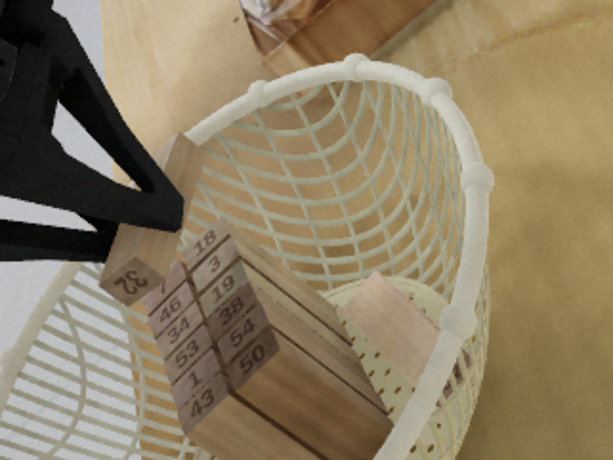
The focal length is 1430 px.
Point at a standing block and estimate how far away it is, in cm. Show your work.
Position in the image: (264, 365)
Edges: (288, 429), (330, 374)
Apparent span = sqrt((330 - 288)**2 + (429 - 374)**2) = 69 px
Real span ~ 2.4 cm
Depth = focal length * real span / apparent span = 1430 * 2.4 / 69 = 49.7 cm
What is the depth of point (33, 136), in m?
0.425
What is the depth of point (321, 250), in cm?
58.6
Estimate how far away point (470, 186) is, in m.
0.443
